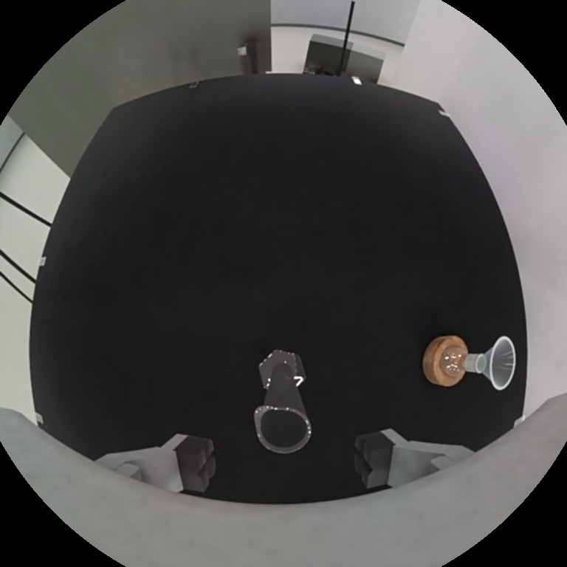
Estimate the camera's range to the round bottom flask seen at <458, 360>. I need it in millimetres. Close to 232 millimetres.
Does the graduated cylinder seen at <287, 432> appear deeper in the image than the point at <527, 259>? no
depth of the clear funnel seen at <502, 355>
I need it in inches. Looks like 6.9 inches.
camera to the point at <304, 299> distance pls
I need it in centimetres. About 30.9 centimetres from the camera.
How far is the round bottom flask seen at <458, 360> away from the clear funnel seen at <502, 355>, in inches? About 2.7 inches apart.
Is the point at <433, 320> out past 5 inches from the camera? yes
